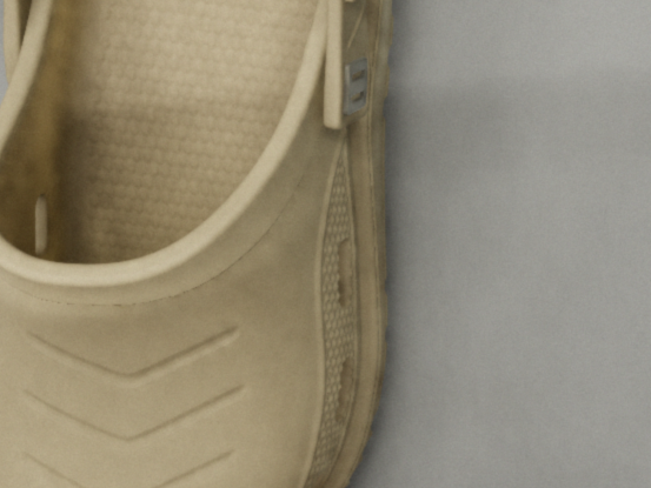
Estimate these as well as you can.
1. Please determine how far apart the surface at column 466, row 302 and the beige clog located at column 211, row 271 are. Use a full sentence.
The distance from the surface at column 466, row 302 to the beige clog located at column 211, row 271 is 107 mm.
2. Relative to the camera, is the beige clog located at column 211, row 271 nearer than the surface at column 193, row 145? Reply YES or NO.
YES
3. The surface at column 382, row 421 — depth? Use a full sentence.
As far as I can tell, the surface at column 382, row 421 is 336 mm from the camera.
